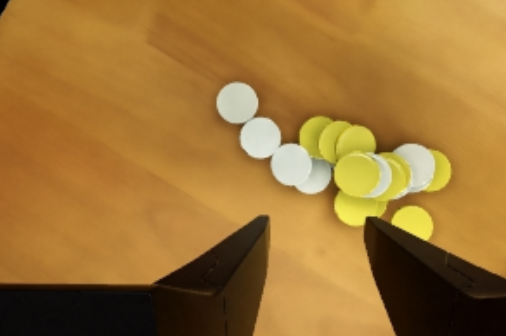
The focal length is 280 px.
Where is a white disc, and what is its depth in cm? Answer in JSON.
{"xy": [233, 101], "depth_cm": 19.0}
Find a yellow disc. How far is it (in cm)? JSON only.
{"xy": [364, 180], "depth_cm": 17.1}
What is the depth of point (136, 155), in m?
0.20
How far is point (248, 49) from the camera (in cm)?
19.4
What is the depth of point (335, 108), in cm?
19.3
